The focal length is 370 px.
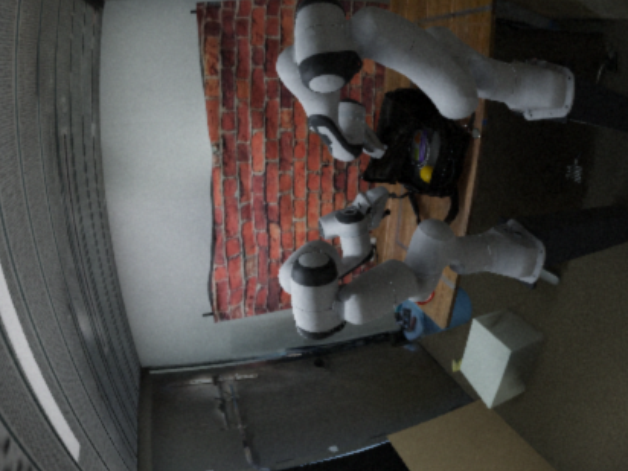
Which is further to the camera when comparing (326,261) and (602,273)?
(602,273)

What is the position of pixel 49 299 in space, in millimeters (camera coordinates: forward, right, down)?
(1159, -1020, 262)

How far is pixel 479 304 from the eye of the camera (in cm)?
240.0

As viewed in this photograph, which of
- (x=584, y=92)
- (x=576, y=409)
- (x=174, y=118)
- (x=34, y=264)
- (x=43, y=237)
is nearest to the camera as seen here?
(x=584, y=92)

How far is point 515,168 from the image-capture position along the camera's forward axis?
1965mm

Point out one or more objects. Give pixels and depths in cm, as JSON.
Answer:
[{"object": "black backpack", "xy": [384, 169], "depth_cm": 136.6}, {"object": "white block", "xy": [499, 334], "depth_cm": 187.0}]

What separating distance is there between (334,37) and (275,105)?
1.076 meters

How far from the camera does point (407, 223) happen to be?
1.649m

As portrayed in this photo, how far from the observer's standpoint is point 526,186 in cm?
190.1

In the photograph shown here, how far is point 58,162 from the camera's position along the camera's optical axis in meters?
1.322

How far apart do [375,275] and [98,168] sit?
1940 mm

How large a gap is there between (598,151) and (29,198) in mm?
2453

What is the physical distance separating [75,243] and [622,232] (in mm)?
2531

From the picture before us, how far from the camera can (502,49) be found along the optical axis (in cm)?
189.1

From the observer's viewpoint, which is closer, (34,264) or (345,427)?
(34,264)

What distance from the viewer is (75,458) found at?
1.024 meters

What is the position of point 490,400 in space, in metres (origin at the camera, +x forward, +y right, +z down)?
(1.893, 1.029, 1.014)

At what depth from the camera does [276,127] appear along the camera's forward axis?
166.5cm
